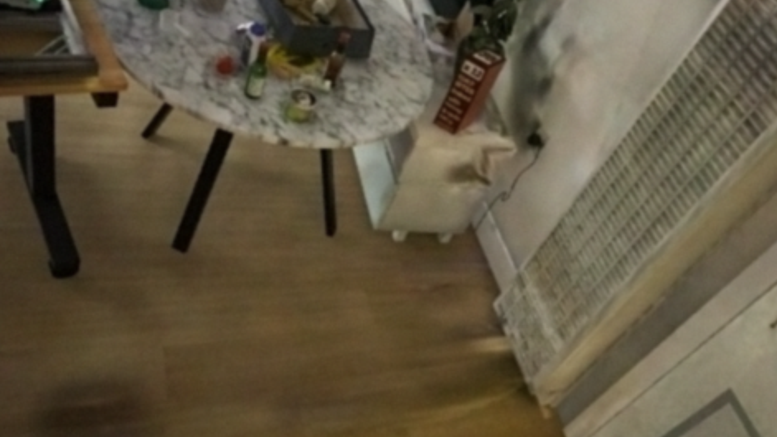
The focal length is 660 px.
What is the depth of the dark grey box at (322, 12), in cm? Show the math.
Physical size: about 32.5 cm
Endpoints: (262, 9), (365, 15)
Size in pixels = sqrt((365 - 262)^2 + (15 - 9)^2) = 103 px
Distance = focal length * physical size / size in pixels = 660 * 32.5 / 103 = 208.3 cm
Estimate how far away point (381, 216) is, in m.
2.540
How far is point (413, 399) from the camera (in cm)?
228.4
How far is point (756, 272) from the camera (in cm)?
177.7
